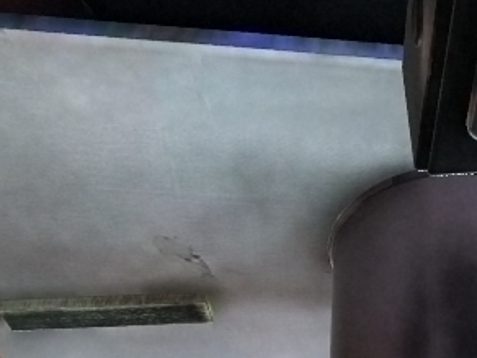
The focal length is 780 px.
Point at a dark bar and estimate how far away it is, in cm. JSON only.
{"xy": [165, 311], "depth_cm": 21.3}
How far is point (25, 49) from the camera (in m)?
0.151
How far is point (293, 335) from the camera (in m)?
0.229
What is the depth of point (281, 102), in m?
0.160
